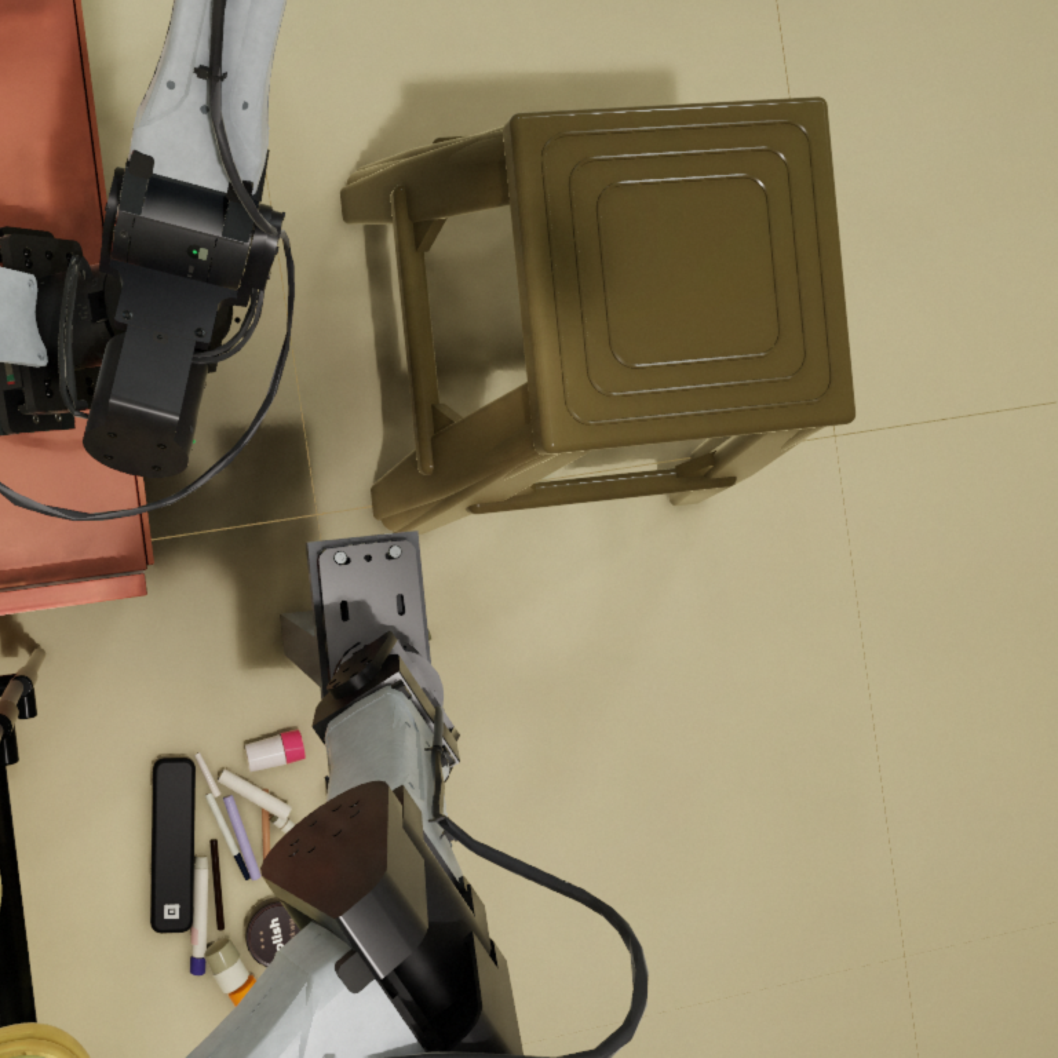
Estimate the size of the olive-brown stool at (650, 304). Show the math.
Real size ~ 37.9 cm
Endpoints: (403, 330), (844, 284)
Size in the image = sqrt((844 - 403)**2 + (330 - 284)**2) = 443 px
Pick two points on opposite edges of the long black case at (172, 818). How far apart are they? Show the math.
Real size ~ 17.9 cm
Endpoints: (171, 932), (174, 756)
Size in the image = sqrt((174 - 171)**2 + (932 - 756)**2) = 176 px
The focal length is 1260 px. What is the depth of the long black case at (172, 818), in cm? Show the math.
Distance from the camera = focal length * real size / size in the image = 1260 * 17.9 / 176 = 128.1 cm
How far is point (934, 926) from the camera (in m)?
1.447
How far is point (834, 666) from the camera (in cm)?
142.2
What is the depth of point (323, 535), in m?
1.322
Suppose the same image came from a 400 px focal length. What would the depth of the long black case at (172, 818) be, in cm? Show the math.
Distance from the camera = focal length * real size / size in the image = 400 * 17.9 / 176 = 40.7 cm
